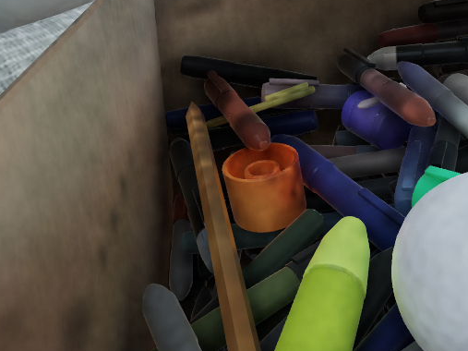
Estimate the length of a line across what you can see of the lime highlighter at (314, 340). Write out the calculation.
True span ≈ 1.5 cm
Endpoints: (281, 332), (352, 350)
Span in pixels = √((352 - 281)² + (350 - 332)²) = 73 px
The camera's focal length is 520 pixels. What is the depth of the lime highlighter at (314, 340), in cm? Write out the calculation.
Depth = focal length × true span / span in pixels = 520 × 1.5 / 73 = 10.7 cm
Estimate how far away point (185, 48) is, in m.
0.230
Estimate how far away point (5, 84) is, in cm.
138.0
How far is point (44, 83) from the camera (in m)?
0.100
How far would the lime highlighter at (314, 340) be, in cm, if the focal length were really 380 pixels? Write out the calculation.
Depth = focal length × true span / span in pixels = 380 × 1.5 / 73 = 7.8 cm
